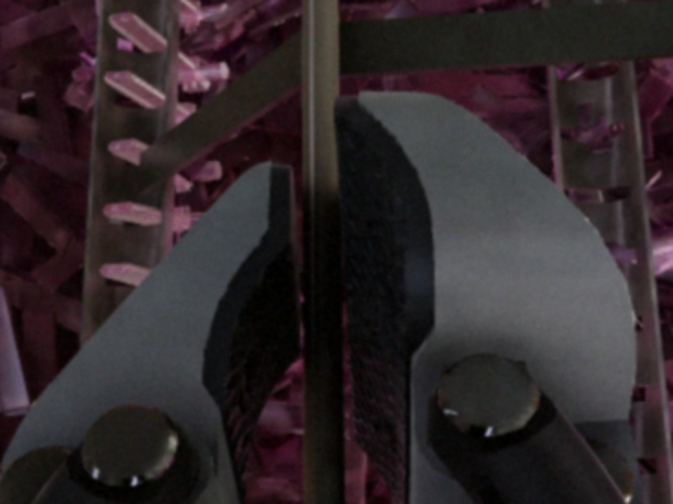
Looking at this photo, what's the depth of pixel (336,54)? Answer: Pixel (336,54) sits about 0.132 metres away.
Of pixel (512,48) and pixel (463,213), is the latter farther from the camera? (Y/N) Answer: N.
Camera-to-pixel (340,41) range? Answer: About 0.137 metres from the camera.
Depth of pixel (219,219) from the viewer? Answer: That's 0.111 metres.
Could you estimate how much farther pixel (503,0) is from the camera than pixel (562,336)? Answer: Pixel (503,0) is 0.128 metres farther back.
